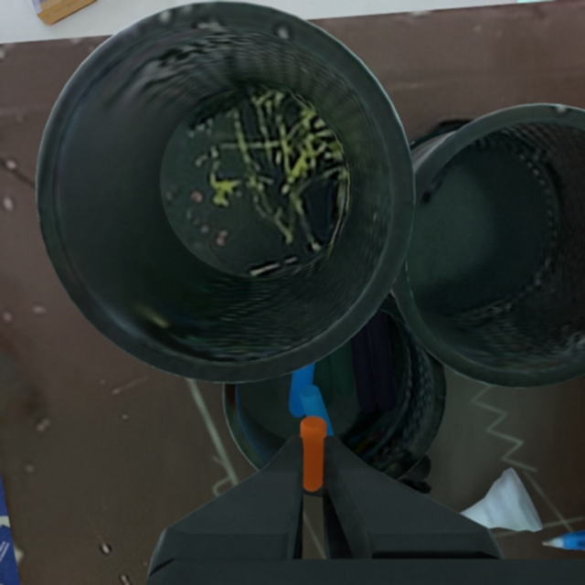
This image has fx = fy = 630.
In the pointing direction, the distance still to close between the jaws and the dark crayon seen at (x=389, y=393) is 0.040 m.
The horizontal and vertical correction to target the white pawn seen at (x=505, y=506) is 0.065 m to the right and 0.039 m down.
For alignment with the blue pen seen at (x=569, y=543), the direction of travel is right.
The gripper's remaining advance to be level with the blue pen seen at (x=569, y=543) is 0.025 m.
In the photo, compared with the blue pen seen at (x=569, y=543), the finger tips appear higher.
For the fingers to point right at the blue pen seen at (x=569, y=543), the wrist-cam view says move down.
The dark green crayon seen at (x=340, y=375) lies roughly 0.042 m from the fingertips.
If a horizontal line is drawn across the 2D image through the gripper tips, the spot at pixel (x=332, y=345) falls above it.
